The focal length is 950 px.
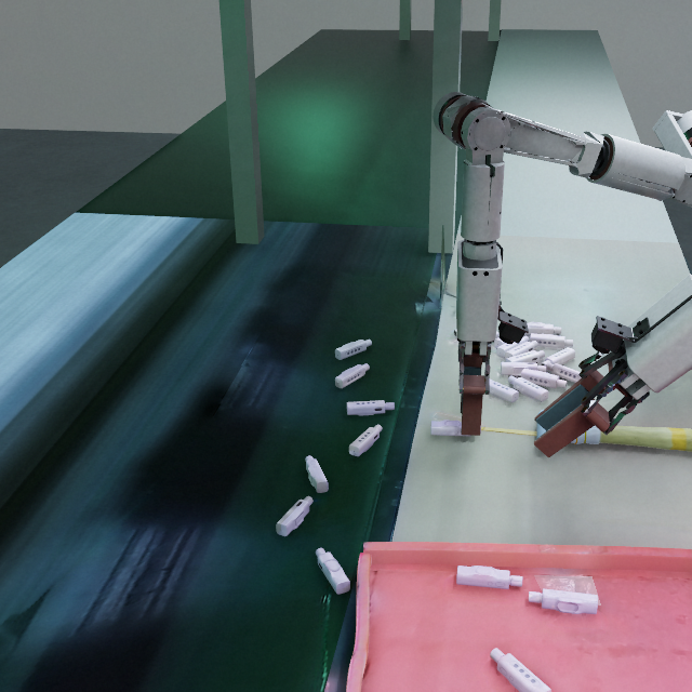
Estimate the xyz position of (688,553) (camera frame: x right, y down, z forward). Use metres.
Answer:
(0.303, 0.183, 0.842)

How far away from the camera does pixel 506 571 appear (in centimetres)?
83.0

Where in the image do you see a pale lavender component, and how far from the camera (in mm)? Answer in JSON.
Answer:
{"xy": [562, 597], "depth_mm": 797}

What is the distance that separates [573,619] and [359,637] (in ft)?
0.60

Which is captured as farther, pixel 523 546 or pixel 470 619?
pixel 523 546

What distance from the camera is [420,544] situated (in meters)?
0.86

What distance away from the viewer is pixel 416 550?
2.801ft

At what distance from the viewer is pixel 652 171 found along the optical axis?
101.5cm

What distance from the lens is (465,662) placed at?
75.3 centimetres

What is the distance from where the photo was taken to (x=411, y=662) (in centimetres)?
75.3

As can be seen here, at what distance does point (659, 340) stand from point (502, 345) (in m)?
0.44

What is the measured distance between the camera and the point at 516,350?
4.068 ft

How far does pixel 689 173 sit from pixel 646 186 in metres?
0.06

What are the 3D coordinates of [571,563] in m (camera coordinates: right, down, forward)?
(0.201, 0.194, 0.849)

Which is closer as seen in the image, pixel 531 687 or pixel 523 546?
pixel 531 687

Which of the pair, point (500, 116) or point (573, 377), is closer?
point (500, 116)

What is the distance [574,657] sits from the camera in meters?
0.76

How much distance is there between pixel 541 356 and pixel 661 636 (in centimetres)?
51.4
